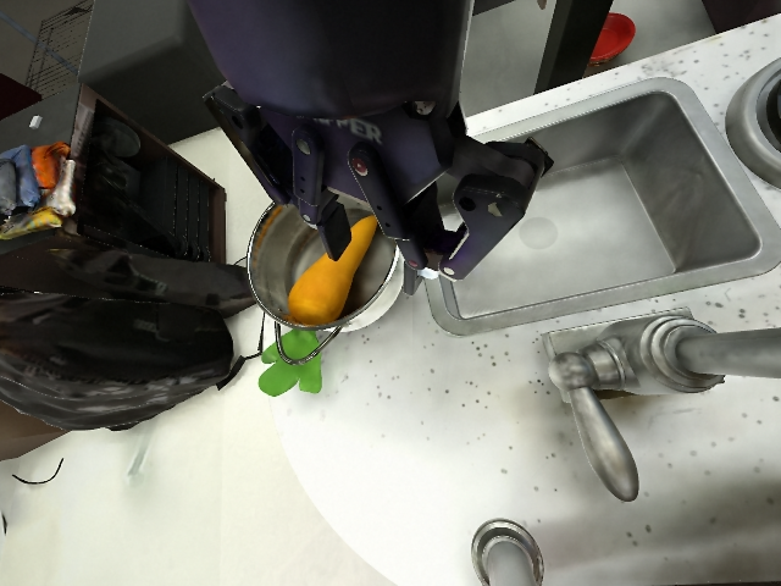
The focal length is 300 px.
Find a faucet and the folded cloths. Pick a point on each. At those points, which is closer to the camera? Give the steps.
Faucet: at (709, 354), depth ≈ 12.5 cm
Folded cloths: at (31, 167), depth ≈ 60.0 cm
Depths: 12.5 < 60.0
Closer to the camera: faucet
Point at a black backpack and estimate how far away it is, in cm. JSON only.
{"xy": [149, 282], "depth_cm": 72.4}
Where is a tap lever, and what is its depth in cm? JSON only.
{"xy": [575, 374], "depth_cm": 17.3}
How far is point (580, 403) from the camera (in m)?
0.17
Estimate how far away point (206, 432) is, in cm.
90.6
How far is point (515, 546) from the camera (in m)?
0.19
